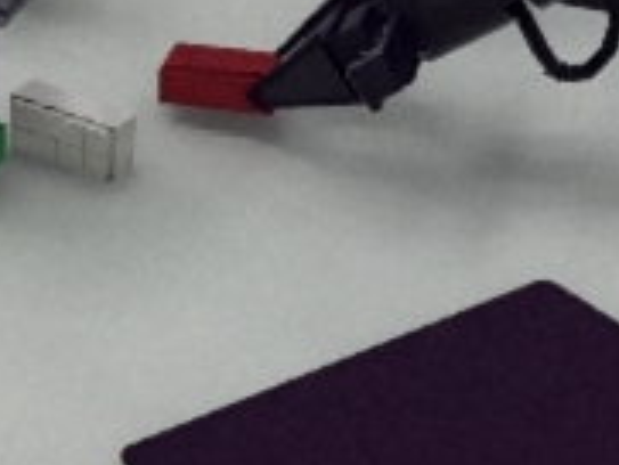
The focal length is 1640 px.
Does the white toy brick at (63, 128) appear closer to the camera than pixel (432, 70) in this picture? yes
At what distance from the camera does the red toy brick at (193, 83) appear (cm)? 88 centimetres
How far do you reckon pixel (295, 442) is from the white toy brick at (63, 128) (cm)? 24 centimetres
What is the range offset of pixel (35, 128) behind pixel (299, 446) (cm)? 17 centimetres
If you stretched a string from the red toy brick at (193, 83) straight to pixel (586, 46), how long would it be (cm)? 29 centimetres
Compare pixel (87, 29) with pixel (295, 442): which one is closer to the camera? pixel (295, 442)
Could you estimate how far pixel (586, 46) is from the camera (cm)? 104 centimetres
